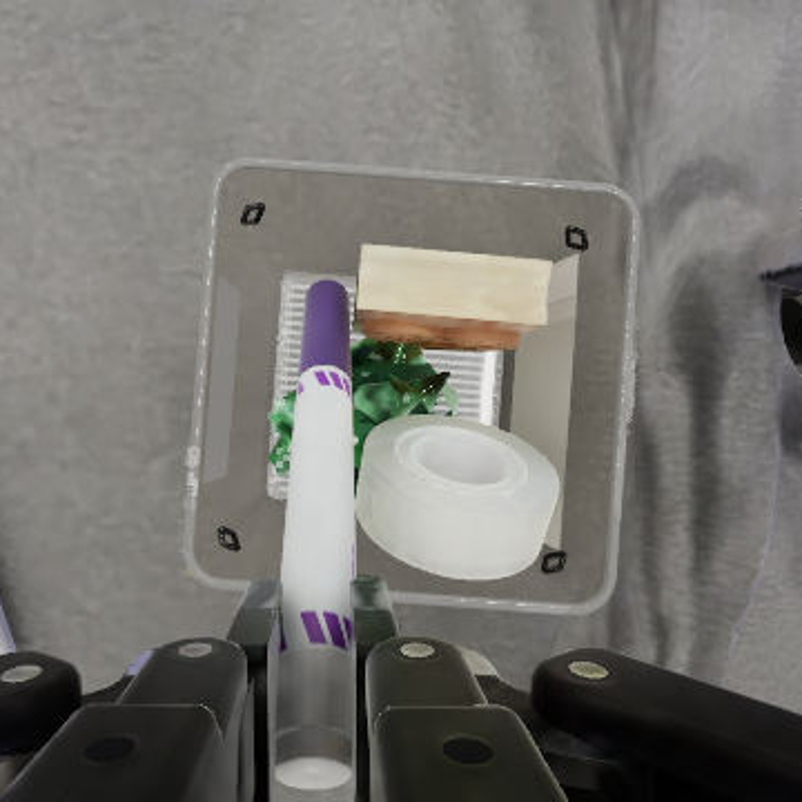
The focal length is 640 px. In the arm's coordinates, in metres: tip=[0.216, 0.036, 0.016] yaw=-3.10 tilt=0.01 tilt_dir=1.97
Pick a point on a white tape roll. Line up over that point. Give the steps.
White tape roll: pixel (493, 509)
Where the gripper would land: (321, 592)
Error right in the picture: about 0.041 m
Error up in the picture: about 0.018 m
Picture right, in the arm's axes = (cos(yaw), sin(yaw)) = (cos(-3.10), sin(-3.10)) = (-0.999, -0.042)
Picture up, in the arm's axes = (-sin(yaw), cos(yaw)) = (0.042, -0.999)
Move = error right * picture right + error up * picture up = 0.041 * (-0.999, -0.042) + 0.018 * (0.042, -0.999) = (-0.040, -0.020) m
New position = tip + move = (0.216, 0.036) + (-0.040, -0.020) = (0.176, 0.016) m
Distance to move = sqrt((-0.040)^2 + (-0.020)^2) = 0.045 m
Lined up before moving (within 0.02 m)? 0.045 >= 0.02, so no
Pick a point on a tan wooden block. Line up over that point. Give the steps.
Tan wooden block: pixel (451, 319)
Where the gripper would land: (321, 592)
Error right in the picture: about 0.035 m
Error up in the picture: about 0.067 m
Picture right, in the arm's axes = (cos(yaw), sin(yaw)) = (cos(-3.10), sin(-3.10)) = (-0.999, -0.042)
Picture up, in the arm's axes = (-sin(yaw), cos(yaw)) = (0.042, -0.999)
Move = error right * picture right + error up * picture up = 0.035 * (-0.999, -0.042) + 0.067 * (0.042, -0.999) = (-0.032, -0.068) m
New position = tip + move = (0.216, 0.036) + (-0.032, -0.068) = (0.184, -0.032) m
Distance to move = sqrt((-0.032)^2 + (-0.068)^2) = 0.075 m
Lined up before moving (within 0.02 m)? 0.075 >= 0.02, so no
